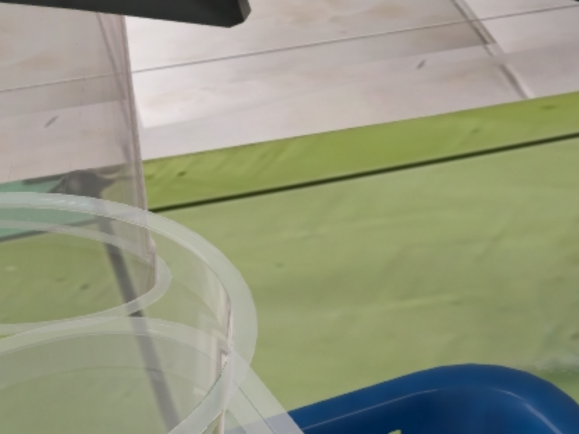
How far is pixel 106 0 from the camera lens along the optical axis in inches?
17.72

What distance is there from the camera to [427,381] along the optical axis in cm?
46.0

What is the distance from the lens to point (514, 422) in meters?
0.45

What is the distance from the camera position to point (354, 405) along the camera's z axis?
45.3 cm

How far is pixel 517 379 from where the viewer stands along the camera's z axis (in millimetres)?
458

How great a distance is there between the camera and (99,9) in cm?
45.2
